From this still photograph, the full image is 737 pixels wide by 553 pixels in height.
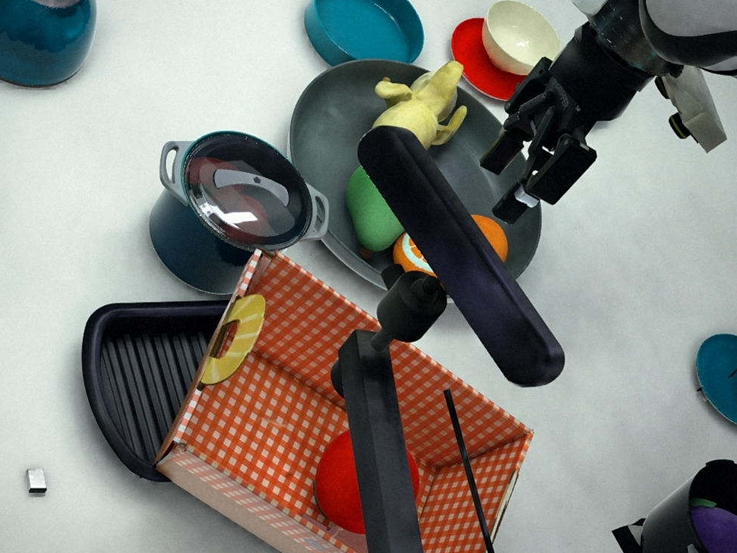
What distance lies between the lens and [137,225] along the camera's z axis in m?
1.800

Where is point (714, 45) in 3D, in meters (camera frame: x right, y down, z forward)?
(0.249, -0.167, 1.587)

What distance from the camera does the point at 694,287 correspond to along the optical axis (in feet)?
6.789

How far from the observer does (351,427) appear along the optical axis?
4.215ft

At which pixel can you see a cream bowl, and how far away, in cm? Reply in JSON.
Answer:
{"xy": [505, 39], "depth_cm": 210.7}

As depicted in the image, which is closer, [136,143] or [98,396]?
[98,396]

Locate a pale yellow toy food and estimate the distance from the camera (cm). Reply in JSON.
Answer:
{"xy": [418, 106], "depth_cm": 193.4}

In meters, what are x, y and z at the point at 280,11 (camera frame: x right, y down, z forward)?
(-0.080, -0.242, 2.006)

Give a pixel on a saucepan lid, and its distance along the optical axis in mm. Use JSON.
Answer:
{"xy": [226, 200], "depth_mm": 1736}

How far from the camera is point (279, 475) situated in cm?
169.1

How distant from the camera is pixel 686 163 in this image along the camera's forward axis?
2.156m

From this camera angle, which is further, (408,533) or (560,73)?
(560,73)

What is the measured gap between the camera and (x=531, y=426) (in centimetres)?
188.4

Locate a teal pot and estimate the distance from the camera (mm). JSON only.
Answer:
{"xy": [170, 217], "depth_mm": 1757}

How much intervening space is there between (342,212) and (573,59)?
25.9 cm

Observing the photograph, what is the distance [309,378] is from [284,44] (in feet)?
1.280

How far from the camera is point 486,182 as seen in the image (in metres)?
2.004

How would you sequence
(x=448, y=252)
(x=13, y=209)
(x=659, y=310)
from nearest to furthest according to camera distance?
(x=448, y=252) < (x=13, y=209) < (x=659, y=310)

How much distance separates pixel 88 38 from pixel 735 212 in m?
0.690

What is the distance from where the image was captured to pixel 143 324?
1726 millimetres

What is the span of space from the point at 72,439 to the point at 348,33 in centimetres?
54.4
